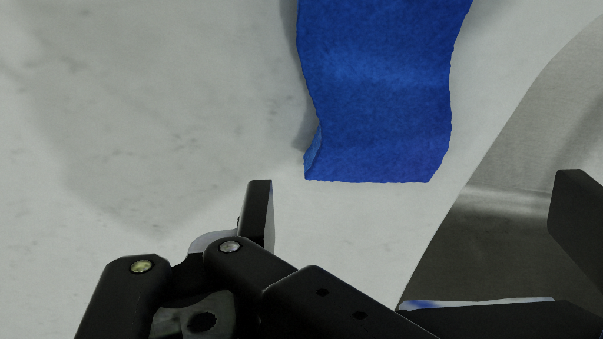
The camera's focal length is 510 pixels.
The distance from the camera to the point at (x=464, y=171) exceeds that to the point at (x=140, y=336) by 221 mm.
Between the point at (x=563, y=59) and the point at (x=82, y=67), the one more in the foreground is the point at (x=82, y=67).
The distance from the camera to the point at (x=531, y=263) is 625 mm.
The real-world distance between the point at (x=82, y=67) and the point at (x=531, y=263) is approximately 564 mm.
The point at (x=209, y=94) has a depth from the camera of 269 mm.
